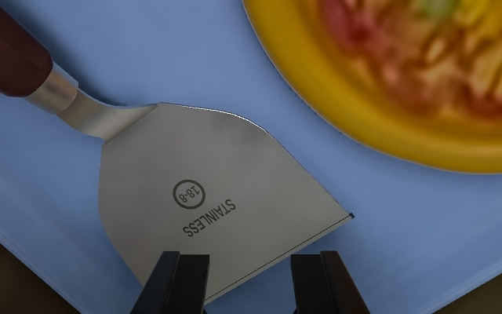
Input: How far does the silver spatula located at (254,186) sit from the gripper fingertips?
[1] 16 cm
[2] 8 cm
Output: 2
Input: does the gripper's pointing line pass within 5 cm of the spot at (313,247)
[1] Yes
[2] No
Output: 1
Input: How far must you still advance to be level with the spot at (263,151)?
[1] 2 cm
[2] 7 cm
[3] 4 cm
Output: 2
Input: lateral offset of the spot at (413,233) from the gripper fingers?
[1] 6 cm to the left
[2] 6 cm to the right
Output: 2
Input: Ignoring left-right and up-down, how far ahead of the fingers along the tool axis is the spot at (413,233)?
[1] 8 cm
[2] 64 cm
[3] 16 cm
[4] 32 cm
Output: 1
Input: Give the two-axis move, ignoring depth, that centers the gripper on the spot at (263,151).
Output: 0 cm to the right, then 2 cm up
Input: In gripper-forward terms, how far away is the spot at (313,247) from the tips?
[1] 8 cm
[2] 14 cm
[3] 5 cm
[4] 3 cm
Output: 1
